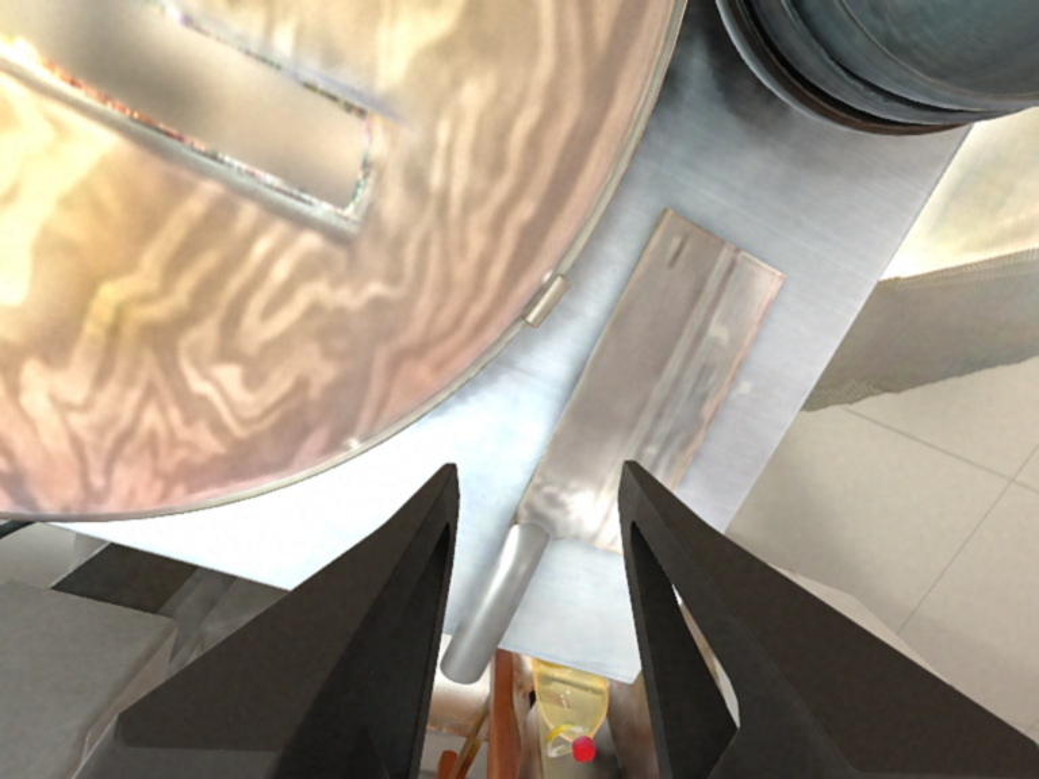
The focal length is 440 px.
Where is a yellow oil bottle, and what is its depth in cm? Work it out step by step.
Position in the image: (574, 699)
Endpoints: (538, 708), (608, 698)
Apparent size = √((608 - 538)² + (708 - 698)²) = 71 px
Physical size ≈ 16.6 cm
Depth = focal length × physical size / apparent size = 440 × 16.6 / 71 = 102.9 cm
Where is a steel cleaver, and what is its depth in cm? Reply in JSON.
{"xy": [670, 337], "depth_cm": 25.7}
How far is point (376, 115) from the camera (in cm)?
15.2
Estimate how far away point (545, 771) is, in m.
1.043
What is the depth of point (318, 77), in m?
0.147
